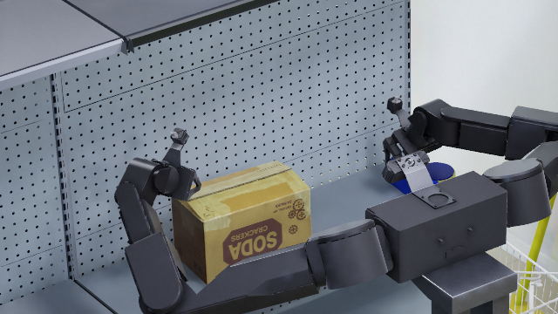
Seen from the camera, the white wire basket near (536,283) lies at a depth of 5.1 m.
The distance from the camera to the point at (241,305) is 4.1 m.
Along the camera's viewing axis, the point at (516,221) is 4.2 m out.
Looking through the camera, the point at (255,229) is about 4.5 m away.
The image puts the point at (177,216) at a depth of 4.5 m.
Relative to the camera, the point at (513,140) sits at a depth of 4.6 m.
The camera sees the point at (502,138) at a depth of 4.6 m.
